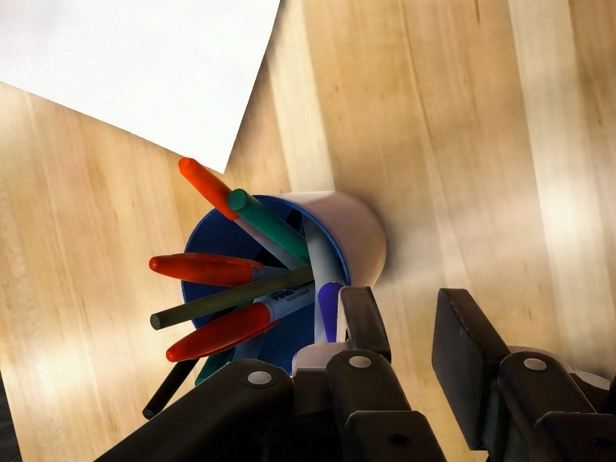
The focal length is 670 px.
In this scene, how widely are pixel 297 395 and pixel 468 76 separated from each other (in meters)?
0.26

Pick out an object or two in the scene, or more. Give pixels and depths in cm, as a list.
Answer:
- olive green pencil (220, 304): 28.1 cm

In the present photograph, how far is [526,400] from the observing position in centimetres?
11.2

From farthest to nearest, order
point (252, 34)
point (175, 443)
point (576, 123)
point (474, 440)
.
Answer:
point (252, 34) → point (576, 123) → point (474, 440) → point (175, 443)

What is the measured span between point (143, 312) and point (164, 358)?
1.28 inches

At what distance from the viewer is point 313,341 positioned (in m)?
0.33

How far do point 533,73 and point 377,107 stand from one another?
0.08 m

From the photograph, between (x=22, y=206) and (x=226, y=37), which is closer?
(x=226, y=37)

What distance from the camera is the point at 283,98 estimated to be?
1.232ft

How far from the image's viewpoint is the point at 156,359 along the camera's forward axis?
439 millimetres

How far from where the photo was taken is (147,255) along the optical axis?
1.401ft

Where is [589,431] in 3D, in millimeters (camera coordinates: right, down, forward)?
(40, 29, 96)

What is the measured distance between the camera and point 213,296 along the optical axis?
0.921 ft

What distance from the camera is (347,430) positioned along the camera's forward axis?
9.9 centimetres

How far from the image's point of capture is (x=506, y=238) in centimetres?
34.5

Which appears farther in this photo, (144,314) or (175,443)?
(144,314)

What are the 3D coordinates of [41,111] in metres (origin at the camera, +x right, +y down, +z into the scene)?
(-0.173, -0.077, 0.438)

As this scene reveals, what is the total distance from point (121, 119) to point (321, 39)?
0.438ft
